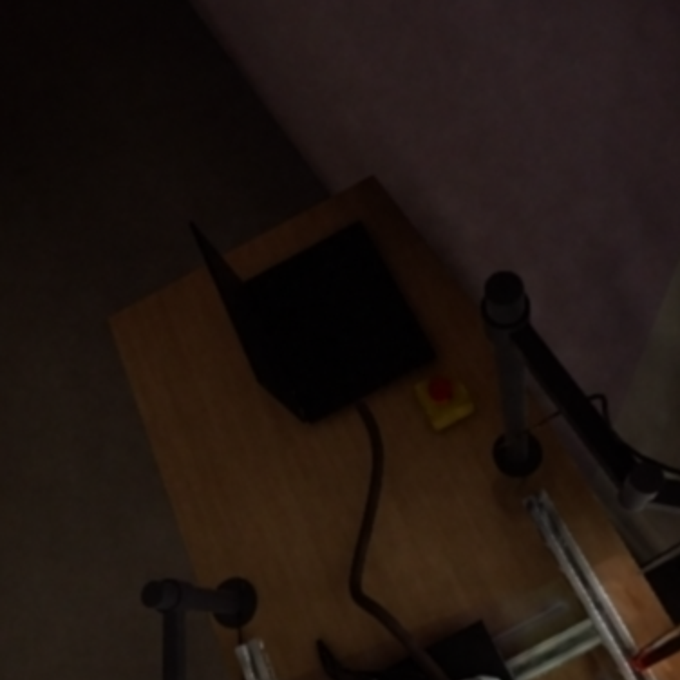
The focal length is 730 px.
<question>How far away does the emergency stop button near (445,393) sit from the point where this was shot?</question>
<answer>1099 mm</answer>
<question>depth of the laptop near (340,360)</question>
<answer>1224 mm</answer>
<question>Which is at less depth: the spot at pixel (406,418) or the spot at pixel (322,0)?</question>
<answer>The spot at pixel (322,0)</answer>
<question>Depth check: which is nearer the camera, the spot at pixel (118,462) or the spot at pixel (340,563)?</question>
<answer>The spot at pixel (340,563)</answer>
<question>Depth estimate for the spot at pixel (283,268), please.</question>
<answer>1317 mm</answer>
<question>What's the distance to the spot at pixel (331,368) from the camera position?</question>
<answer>1223 mm</answer>
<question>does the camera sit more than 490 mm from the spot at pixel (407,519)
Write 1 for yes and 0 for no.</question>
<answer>1</answer>
